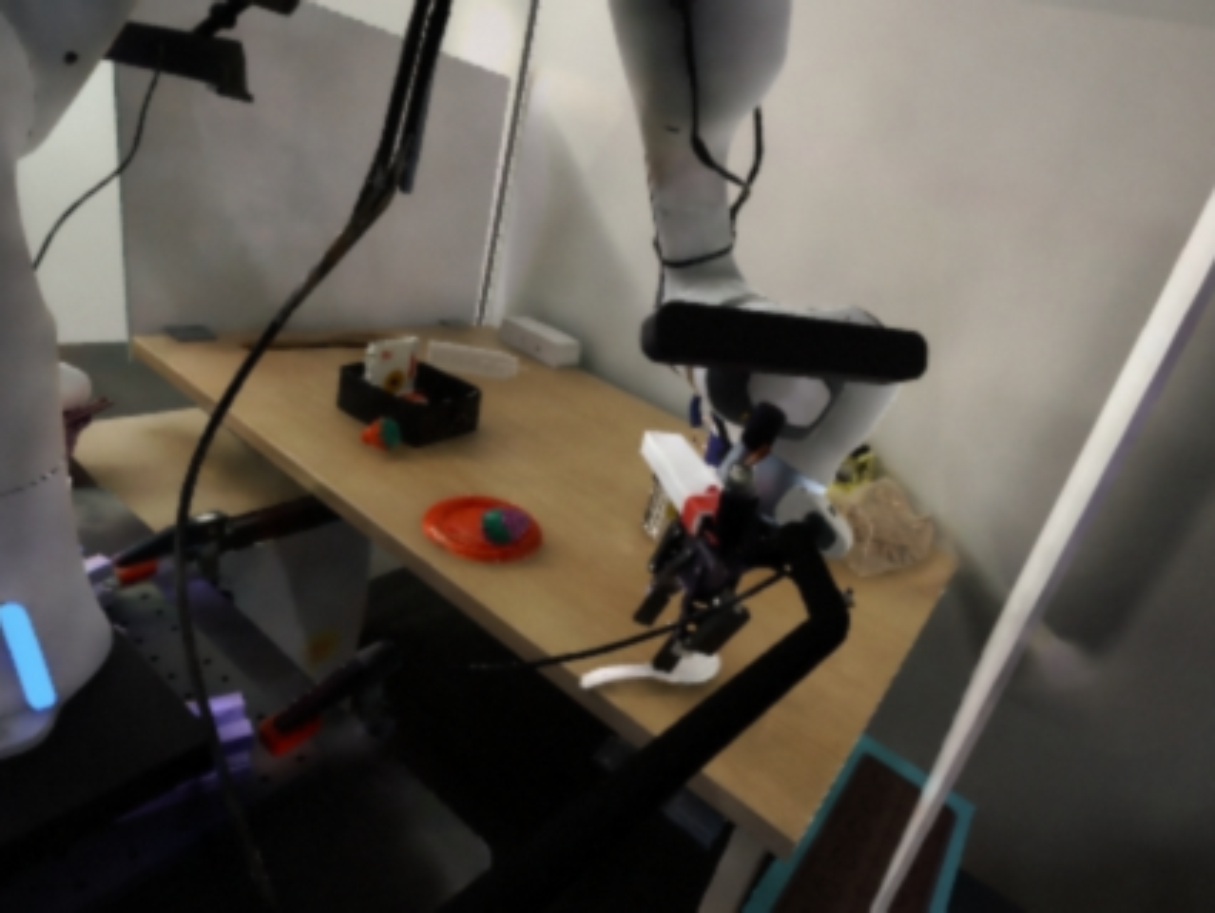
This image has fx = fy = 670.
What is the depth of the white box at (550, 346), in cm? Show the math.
Actual size ≈ 19.7 cm
Edge pixels: (502, 322), (578, 360)
Size in pixels = √((578 - 502)² + (360 - 322)²) = 85 px
Distance from the camera = focal length · actual size / size in pixels = 670 · 19.7 / 85 = 155.3 cm
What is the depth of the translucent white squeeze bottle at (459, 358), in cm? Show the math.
Actual size ≈ 15.4 cm
Edge pixels: (428, 353), (512, 367)
Size in pixels = √((512 - 428)² + (367 - 353)²) = 85 px
Distance from the camera = focal length · actual size / size in pixels = 670 · 15.4 / 85 = 121.4 cm
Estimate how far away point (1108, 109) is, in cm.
95.6
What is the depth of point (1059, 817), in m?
1.175
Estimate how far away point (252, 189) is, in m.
1.118
